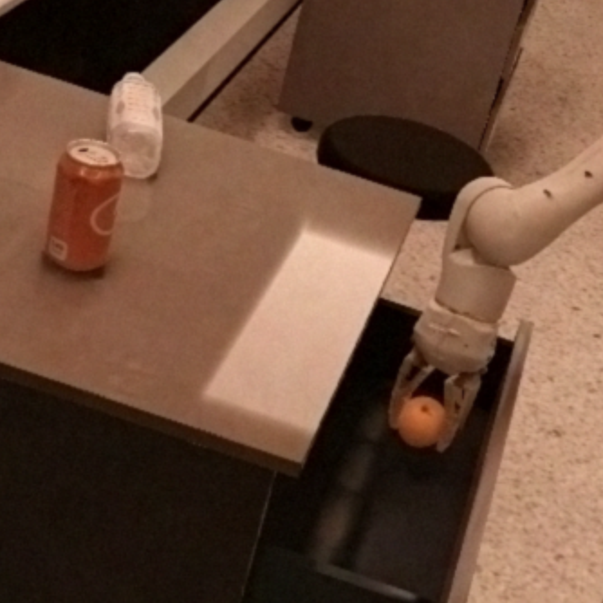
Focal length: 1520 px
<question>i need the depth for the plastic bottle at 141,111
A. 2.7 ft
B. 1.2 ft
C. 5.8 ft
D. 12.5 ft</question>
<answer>C</answer>
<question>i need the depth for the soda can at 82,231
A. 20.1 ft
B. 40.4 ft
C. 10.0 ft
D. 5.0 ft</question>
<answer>D</answer>
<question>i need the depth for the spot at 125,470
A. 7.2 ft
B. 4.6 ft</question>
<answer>B</answer>
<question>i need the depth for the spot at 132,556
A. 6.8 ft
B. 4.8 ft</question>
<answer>B</answer>
